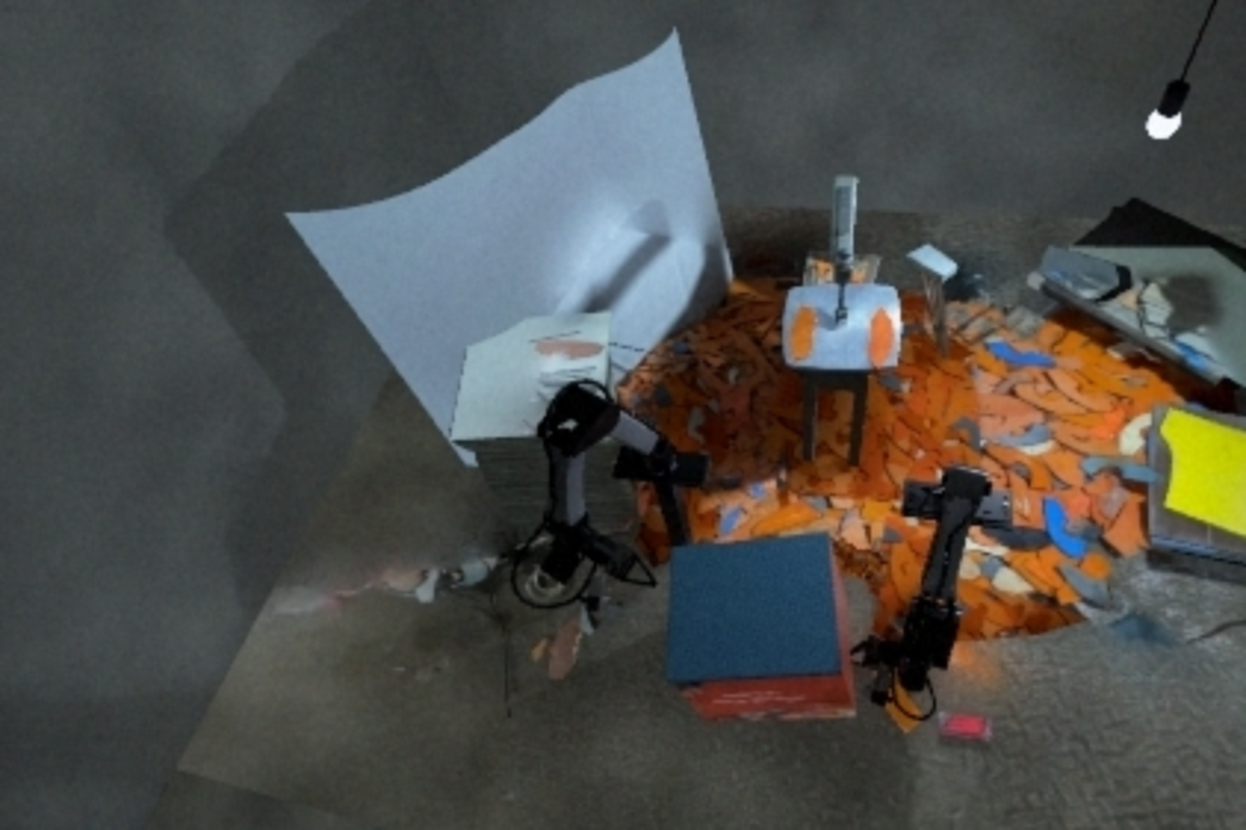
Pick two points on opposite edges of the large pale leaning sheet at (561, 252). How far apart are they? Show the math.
True span ≈ 102.4 cm
Edge pixels: (378, 341), (711, 181)
Span in the image = √((711 - 378)² + (341 - 181)²) = 369 px
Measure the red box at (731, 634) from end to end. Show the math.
True span ≈ 36.9 cm
Edge pixels: (667, 641), (847, 623)
Span in the image = √((847 - 667)² + (641 - 623)²) = 181 px
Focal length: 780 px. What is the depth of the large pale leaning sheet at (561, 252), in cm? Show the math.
Depth = focal length · true span / span in the image = 780 · 102.4 / 369 = 216.5 cm
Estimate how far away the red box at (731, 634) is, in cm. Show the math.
Depth = focal length · true span / span in the image = 780 · 36.9 / 181 = 159.0 cm
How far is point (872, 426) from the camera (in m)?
2.111
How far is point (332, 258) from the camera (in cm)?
175.8
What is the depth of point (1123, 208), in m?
2.347
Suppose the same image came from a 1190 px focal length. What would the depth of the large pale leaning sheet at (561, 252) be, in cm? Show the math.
Depth = focal length · true span / span in the image = 1190 · 102.4 / 369 = 330.2 cm
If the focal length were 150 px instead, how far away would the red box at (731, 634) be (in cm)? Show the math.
Depth = focal length · true span / span in the image = 150 · 36.9 / 181 = 30.6 cm
